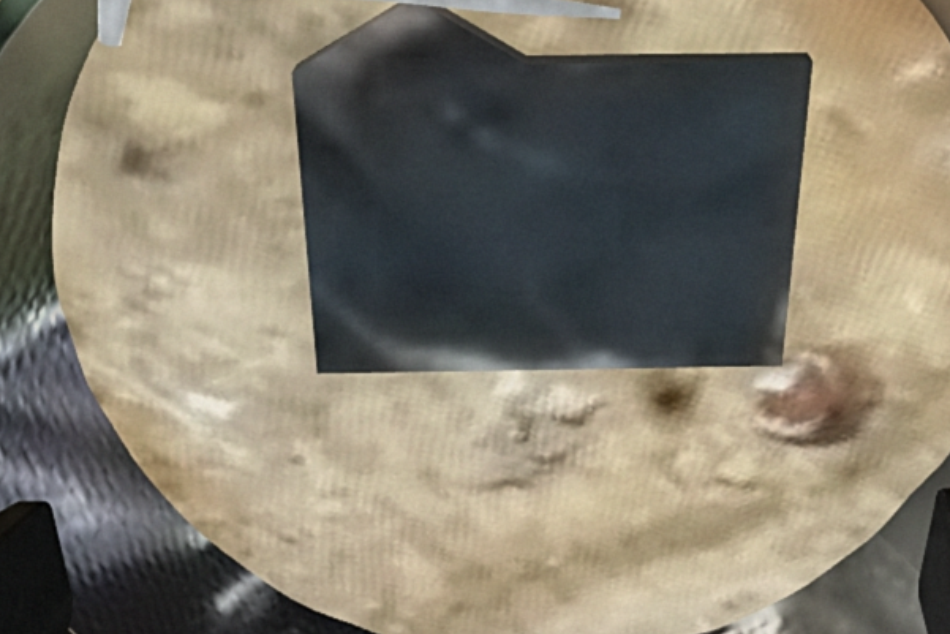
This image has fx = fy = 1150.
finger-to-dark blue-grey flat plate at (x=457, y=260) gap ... 6 cm
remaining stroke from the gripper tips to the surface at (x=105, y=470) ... 7 cm
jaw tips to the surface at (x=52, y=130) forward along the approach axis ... 7 cm
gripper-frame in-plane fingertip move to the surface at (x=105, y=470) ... left by 7 cm and down by 5 cm
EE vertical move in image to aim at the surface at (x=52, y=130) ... up
